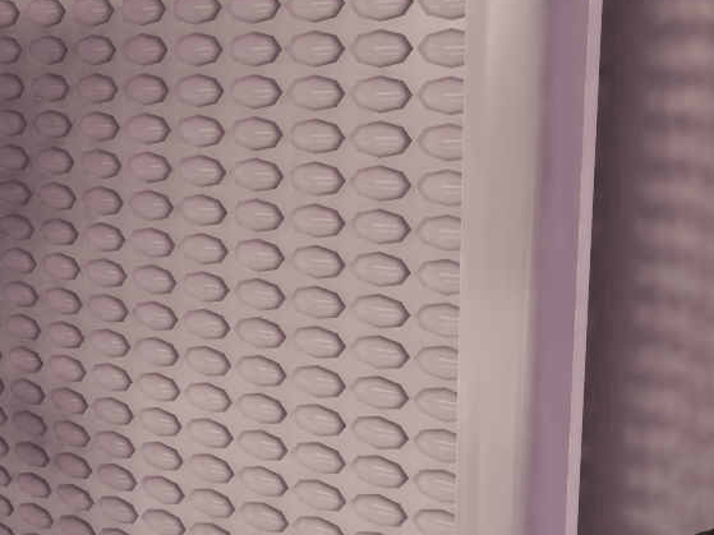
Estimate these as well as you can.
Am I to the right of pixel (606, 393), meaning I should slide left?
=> No
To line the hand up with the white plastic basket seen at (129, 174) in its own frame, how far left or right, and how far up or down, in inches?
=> Left by 1.6 inches and down by 1.5 inches
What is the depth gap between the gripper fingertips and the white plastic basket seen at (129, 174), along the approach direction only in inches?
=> 8.0 inches
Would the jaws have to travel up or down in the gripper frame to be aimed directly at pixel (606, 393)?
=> Down
